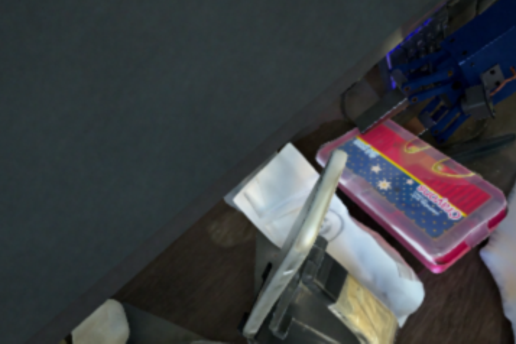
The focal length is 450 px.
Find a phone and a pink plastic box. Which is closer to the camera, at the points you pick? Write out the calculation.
Phone: at (302, 243), depth ≈ 23.1 cm
Pink plastic box: at (458, 207), depth ≈ 37.6 cm
Comparison: 23.1 < 37.6
Closer: phone
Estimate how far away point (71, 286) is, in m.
0.232
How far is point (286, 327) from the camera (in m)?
0.319
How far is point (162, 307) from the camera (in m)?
0.406
